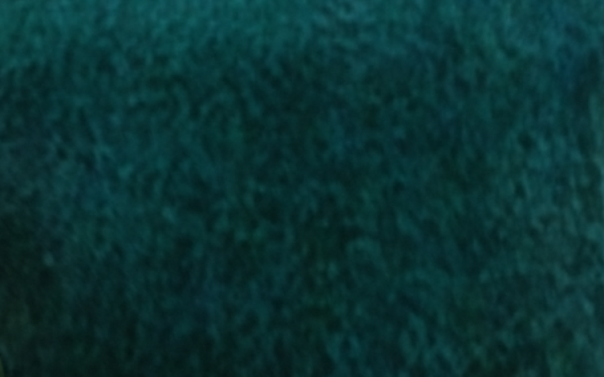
1. What's the distance from my viewpoint to pixel [61, 118]? Answer in a sentence.
In this image, the depth of pixel [61, 118] is roughly 9.0cm.
2. Distance, pixel [227, 312] to pixel [21, 252]? Answer in a sentence.
distance from pixel [227, 312] to pixel [21, 252] is roughly 1.3cm
3. what is distance between pixel [118, 51] and pixel [408, 98]
Answer in a sentence.
The direct distance between pixel [118, 51] and pixel [408, 98] works out to 1.7cm.
